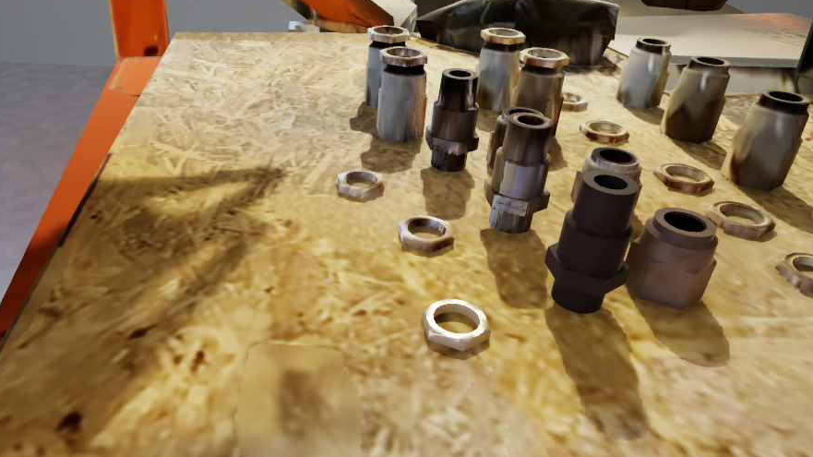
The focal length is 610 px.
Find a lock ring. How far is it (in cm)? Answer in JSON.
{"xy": [524, 55], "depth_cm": 34.7}
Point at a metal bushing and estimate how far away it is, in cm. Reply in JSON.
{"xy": [531, 166], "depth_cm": 25.1}
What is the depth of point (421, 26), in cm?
54.8
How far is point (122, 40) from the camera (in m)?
0.53
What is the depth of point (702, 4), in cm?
67.5
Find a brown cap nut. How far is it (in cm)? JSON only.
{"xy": [681, 265], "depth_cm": 22.1}
